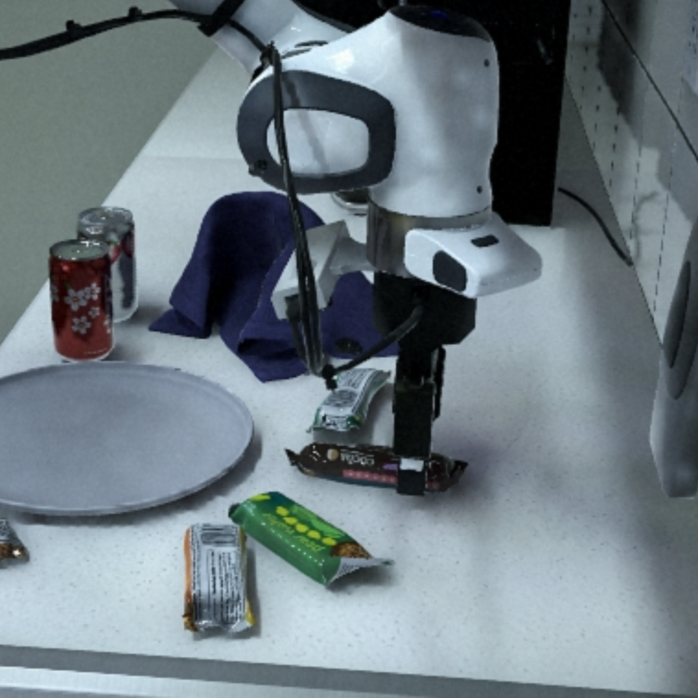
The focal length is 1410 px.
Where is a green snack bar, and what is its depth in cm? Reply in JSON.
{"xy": [339, 417], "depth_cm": 116.3}
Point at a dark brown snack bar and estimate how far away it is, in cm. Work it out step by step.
Location: (378, 465)
Opposite edges: (338, 482), (342, 443)
Size in pixels = √((342 − 338)² + (482 − 443)²) = 39 px
Actual size ≈ 3.0 cm
Distance = focal length × actual size ÷ size in pixels = 1410 × 3.0 ÷ 39 = 108.5 cm
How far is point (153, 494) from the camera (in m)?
1.08
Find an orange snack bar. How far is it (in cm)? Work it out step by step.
Location: (203, 603)
Opposite edges: (184, 576), (246, 577)
Size in pixels = √((246 − 184)² + (577 − 576)²) = 62 px
Actual size ≈ 4.1 cm
Distance = focal length × actual size ÷ size in pixels = 1410 × 4.1 ÷ 62 = 93.2 cm
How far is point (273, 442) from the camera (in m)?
1.16
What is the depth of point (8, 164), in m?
2.90
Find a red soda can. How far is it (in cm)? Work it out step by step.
Location: (83, 314)
Opposite edges: (51, 302), (112, 298)
Size in pixels = √((112 − 51)² + (302 − 298)²) = 61 px
Actual size ≈ 5.5 cm
Distance = focal length × actual size ÷ size in pixels = 1410 × 5.5 ÷ 61 = 127.1 cm
